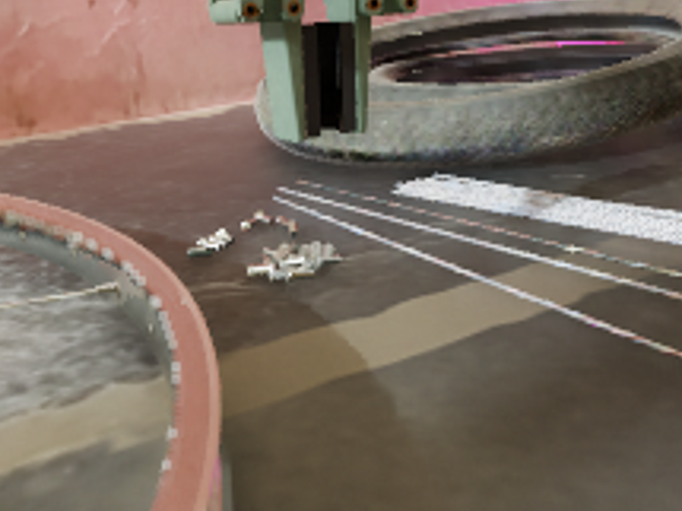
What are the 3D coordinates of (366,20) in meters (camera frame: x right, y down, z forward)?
(0.011, -0.104, 0.324)

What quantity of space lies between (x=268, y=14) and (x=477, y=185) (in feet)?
0.721

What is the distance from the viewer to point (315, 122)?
12.77 inches

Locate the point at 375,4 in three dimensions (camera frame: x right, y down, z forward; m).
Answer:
(0.015, -0.109, 0.320)

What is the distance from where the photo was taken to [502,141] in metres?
0.520

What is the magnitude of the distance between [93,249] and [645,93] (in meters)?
0.383

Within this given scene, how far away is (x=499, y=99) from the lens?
1.699 ft

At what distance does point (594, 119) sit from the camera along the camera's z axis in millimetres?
519

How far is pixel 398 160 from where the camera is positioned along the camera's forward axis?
54.8 cm

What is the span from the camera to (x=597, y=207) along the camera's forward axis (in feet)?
1.386

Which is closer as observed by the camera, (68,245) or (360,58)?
(360,58)

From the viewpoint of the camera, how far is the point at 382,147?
1.792 ft

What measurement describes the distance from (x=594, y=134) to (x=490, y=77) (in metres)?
0.408

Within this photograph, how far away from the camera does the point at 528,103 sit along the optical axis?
514 millimetres

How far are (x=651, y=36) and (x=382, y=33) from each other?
27.5 cm

